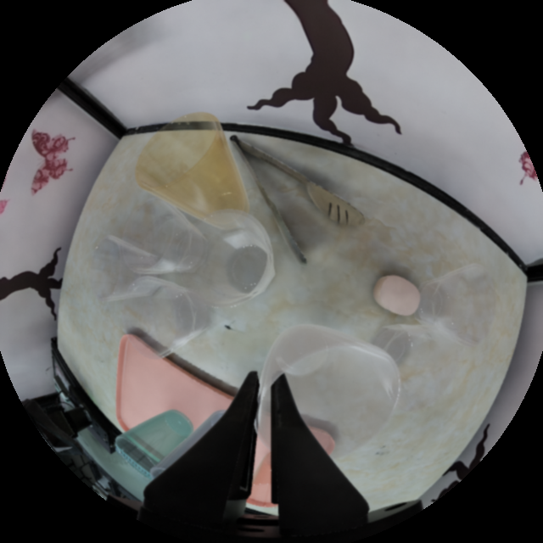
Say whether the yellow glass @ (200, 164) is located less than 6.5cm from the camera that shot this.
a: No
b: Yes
a: No
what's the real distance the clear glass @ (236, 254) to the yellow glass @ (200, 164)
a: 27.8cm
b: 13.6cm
b: 13.6cm
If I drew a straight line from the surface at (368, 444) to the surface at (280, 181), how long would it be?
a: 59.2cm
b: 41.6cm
b: 41.6cm
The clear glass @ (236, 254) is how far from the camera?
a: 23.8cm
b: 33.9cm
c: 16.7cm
a: 23.8cm
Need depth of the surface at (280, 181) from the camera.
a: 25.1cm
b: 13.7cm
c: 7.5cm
a: 25.1cm
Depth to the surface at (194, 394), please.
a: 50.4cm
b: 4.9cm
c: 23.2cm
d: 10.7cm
c: 23.2cm
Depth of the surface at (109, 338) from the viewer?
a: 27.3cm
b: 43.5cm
a: 27.3cm
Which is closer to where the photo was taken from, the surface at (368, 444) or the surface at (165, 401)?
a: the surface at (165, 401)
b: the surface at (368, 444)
b: the surface at (368, 444)
